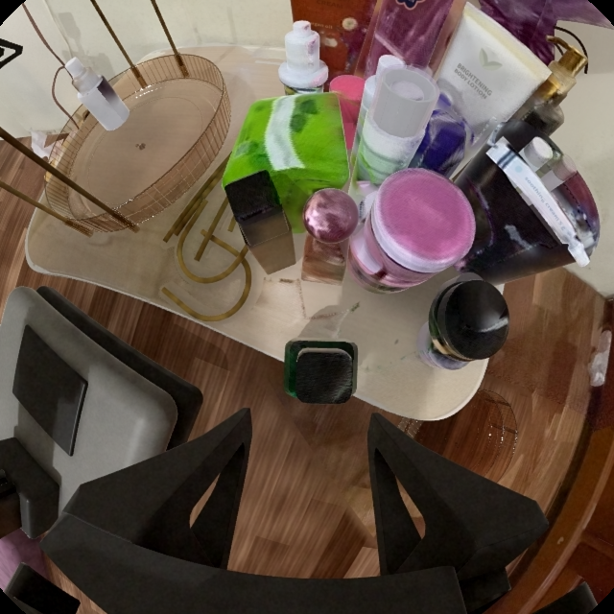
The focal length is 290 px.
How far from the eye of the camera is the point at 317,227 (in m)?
0.157

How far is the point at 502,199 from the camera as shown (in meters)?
0.145

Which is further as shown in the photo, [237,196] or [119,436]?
[119,436]

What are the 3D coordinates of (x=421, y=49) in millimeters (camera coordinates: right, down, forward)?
(88, -197, 144)

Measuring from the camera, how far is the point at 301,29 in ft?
0.460

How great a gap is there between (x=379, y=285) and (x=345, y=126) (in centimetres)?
15.6

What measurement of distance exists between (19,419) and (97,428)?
24.3 cm

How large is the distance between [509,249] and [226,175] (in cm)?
20.9

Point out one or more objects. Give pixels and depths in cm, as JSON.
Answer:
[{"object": "loose gold rod", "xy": [209, 189], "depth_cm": 26.3}, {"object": "thin brown rod", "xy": [54, 173], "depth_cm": 12.5}]

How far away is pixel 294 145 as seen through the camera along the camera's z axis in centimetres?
17.3

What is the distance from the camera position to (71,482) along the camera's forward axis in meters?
0.309

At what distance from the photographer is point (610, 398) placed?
15.69 inches

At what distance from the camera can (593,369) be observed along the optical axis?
47.7 cm

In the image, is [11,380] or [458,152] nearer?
[458,152]

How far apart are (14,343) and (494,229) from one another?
721 mm

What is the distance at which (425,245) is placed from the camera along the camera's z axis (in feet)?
0.476

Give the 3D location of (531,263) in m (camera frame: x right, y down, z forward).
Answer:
(0.161, -0.031, 0.160)

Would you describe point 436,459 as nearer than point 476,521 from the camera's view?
No
